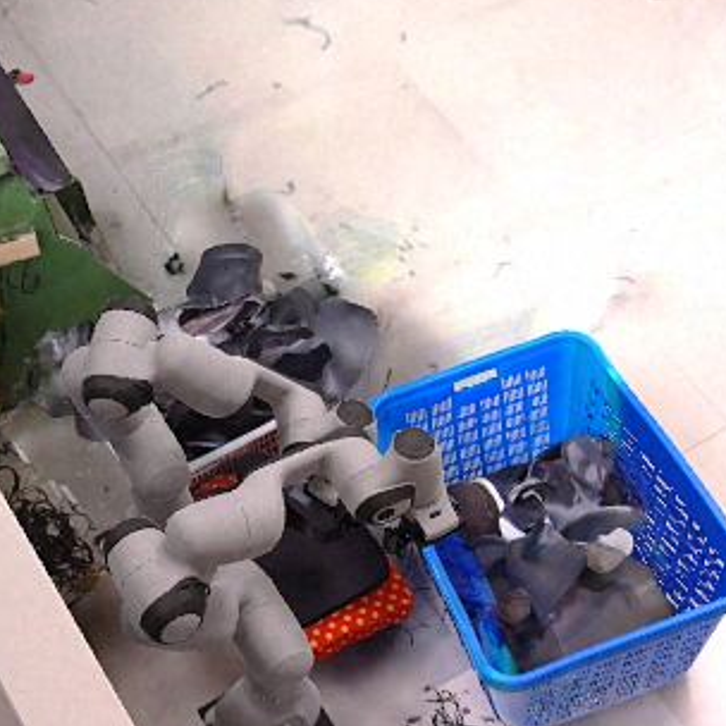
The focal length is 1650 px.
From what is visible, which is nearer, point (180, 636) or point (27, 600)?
point (27, 600)

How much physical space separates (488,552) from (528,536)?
0.09m

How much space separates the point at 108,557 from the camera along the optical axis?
260.1cm

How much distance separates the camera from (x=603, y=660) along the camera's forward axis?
3.04 m

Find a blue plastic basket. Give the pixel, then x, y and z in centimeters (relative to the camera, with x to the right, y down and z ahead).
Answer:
(583,371), at (45.9, 1.7, 342.7)

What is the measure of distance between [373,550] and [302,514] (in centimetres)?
17.3

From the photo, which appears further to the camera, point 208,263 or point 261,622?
point 208,263

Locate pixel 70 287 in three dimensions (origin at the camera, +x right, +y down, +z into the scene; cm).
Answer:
(-65.0, -16.7, 369.4)

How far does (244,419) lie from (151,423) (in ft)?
1.53

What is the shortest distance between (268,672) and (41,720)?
647 mm

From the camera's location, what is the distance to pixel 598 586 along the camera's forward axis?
329.7cm

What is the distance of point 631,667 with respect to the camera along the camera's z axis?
10.299 feet

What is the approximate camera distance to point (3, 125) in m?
3.45

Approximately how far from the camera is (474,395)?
11.221ft

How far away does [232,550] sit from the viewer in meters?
2.55

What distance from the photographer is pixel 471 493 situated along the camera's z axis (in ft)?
11.39

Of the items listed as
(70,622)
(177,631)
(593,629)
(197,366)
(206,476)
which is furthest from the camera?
(206,476)

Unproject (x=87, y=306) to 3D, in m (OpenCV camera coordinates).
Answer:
(-0.625, -0.127, 3.764)
